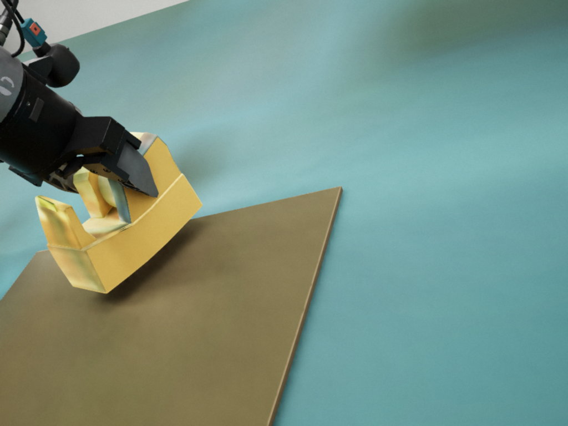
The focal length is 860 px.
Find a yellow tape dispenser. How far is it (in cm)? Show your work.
Location: (81, 252)
Edge pixels: (53, 257), (180, 170)
Size in pixels = √((180 - 53)² + (257 - 170)²) = 154 px
Physical size ≈ 13.2 cm
Depth = focal length × physical size / size in pixels = 860 × 13.2 / 154 = 73.7 cm
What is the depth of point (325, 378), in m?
0.554
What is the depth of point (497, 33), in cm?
95.4
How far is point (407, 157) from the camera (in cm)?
77.6
